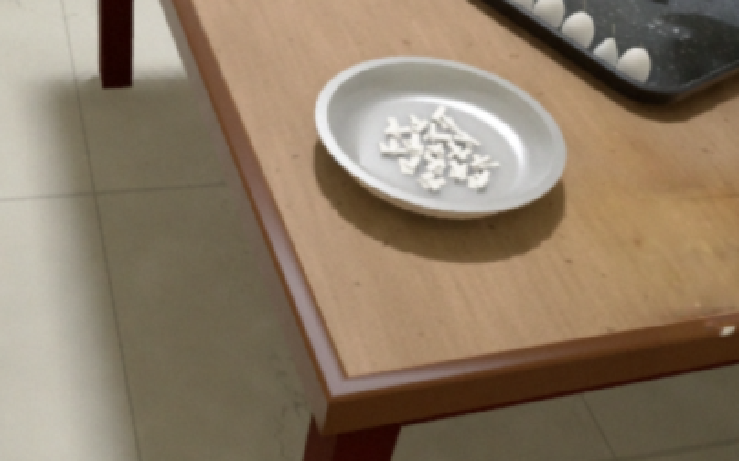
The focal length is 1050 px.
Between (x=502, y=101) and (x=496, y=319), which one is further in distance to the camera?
(x=502, y=101)

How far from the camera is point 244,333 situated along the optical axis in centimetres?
142.2

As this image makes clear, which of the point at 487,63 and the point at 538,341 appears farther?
the point at 487,63

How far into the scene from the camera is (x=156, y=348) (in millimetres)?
1377

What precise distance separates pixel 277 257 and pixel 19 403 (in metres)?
0.67

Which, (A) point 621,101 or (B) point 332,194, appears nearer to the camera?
(B) point 332,194

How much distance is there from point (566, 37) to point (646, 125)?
121mm

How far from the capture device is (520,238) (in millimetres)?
831

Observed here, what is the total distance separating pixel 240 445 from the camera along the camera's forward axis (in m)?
1.29

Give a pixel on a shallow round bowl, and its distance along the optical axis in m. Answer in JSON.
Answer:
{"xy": [487, 99], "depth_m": 0.940}

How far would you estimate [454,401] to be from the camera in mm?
715

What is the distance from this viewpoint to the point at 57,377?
1.31 metres

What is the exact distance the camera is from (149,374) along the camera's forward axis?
4.409 feet

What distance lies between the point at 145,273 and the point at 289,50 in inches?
23.55

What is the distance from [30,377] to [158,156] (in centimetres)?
48.2

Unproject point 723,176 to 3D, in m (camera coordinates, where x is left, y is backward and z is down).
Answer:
(-0.314, -0.940, -0.048)

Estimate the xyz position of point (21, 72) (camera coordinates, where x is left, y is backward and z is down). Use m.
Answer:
(0.598, -1.777, -0.272)

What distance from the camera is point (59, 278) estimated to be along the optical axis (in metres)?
1.44
